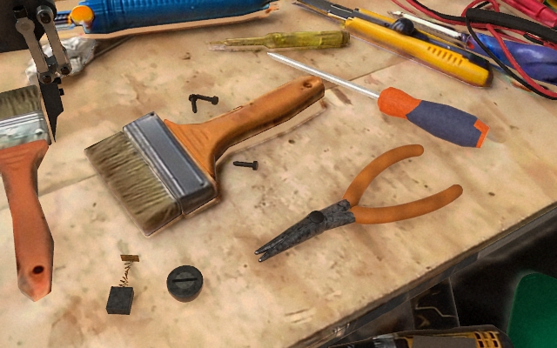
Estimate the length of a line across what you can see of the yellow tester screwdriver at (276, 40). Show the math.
Physical span ≈ 13.3 cm
Opposite edges: (209, 43), (349, 37)
Apparent span = √((349 - 209)² + (43 - 37)²) = 140 px
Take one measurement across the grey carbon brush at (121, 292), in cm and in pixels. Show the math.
Physical span ≈ 3.3 cm
Opposite edges: (117, 314), (127, 266)
Apparent span = √((127 - 117)² + (314 - 266)²) = 49 px
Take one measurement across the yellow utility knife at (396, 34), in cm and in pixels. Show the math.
Physical span ≈ 3.3 cm
Opposite edges: (390, 50), (404, 18)
Apparent span = √((404 - 390)² + (50 - 18)²) = 35 px
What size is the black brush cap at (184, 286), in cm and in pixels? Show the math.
Physical span ≈ 2.4 cm
Opposite edges: (184, 265), (184, 302)
Apparent span = 302 - 265 = 37 px
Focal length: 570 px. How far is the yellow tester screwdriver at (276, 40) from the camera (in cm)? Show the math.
Distance = focal length · physical span / apparent span = 570 · 13.3 / 140 = 54.1 cm
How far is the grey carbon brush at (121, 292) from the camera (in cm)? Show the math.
Distance = focal length · physical span / apparent span = 570 · 3.3 / 49 = 38.4 cm
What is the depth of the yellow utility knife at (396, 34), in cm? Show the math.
Distance = focal length · physical span / apparent span = 570 · 3.3 / 35 = 53.7 cm
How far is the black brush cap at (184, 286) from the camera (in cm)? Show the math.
Distance = focal length · physical span / apparent span = 570 · 2.4 / 37 = 37.0 cm
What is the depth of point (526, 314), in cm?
55.3
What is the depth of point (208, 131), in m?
0.442
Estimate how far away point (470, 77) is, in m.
0.516
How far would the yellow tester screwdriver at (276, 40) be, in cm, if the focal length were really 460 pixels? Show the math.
Distance = focal length · physical span / apparent span = 460 · 13.3 / 140 = 43.7 cm
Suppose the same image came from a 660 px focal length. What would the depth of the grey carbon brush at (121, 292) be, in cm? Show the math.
Distance = focal length · physical span / apparent span = 660 · 3.3 / 49 = 44.4 cm
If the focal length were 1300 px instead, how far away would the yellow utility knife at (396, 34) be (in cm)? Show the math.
Distance = focal length · physical span / apparent span = 1300 · 3.3 / 35 = 122.6 cm
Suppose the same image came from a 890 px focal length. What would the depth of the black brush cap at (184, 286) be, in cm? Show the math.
Distance = focal length · physical span / apparent span = 890 · 2.4 / 37 = 57.7 cm
